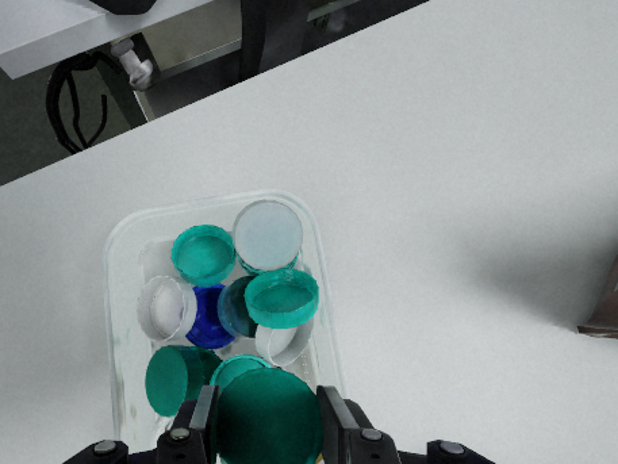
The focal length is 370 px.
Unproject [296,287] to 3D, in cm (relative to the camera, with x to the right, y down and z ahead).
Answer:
(-1.1, 3.4, 21.7)

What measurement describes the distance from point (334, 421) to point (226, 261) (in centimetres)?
14.0

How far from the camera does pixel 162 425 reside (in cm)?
20.1

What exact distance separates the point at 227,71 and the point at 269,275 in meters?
0.751

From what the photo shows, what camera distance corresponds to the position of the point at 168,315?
8.42 inches

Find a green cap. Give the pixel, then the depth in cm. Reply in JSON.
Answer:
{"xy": [287, 307], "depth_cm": 20.1}

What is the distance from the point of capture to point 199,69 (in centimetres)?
82.9

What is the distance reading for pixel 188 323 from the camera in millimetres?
202

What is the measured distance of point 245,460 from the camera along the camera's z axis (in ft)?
0.376

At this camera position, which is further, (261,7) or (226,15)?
(226,15)

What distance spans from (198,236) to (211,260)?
0.069 feet

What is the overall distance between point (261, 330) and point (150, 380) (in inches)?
2.92

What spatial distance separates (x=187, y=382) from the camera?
7.27 inches

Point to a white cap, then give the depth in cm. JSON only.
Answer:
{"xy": [175, 319], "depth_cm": 21.1}

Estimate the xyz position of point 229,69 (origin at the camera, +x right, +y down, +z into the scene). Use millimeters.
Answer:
(-195, -354, 841)

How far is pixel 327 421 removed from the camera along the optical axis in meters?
0.119

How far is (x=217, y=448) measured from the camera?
4.70 inches
